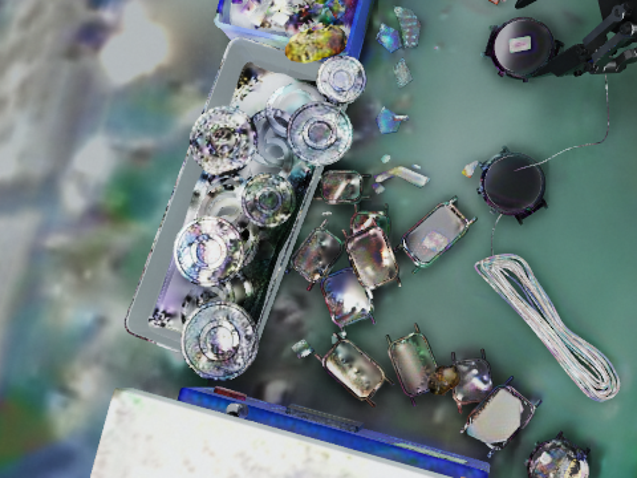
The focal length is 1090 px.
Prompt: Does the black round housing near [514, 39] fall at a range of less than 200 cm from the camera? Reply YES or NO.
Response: YES

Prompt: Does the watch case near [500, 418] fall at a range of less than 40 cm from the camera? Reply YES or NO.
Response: NO

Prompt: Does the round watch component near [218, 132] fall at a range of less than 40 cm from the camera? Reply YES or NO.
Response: NO

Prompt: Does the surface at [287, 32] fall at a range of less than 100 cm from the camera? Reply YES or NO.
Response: YES

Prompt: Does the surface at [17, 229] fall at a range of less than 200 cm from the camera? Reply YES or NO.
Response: YES

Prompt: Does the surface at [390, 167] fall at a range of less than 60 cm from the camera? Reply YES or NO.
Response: NO

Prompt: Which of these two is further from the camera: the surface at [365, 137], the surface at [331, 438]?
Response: The surface at [365, 137], by depth.

